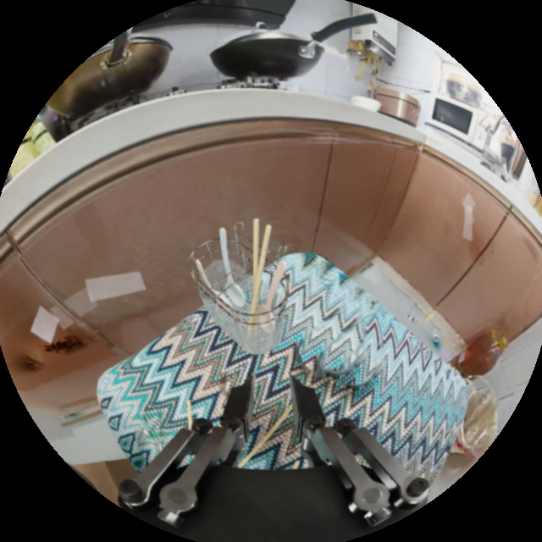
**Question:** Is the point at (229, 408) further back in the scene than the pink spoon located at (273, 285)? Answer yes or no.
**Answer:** No.

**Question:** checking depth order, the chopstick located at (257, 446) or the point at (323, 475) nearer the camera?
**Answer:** point at (323, 475)

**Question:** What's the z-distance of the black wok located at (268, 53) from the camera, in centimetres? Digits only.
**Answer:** 25.5

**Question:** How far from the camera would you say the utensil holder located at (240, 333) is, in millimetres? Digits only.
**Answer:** 236

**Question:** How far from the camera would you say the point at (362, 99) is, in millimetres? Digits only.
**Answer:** 577

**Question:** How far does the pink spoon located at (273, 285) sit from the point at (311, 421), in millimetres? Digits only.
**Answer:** 182

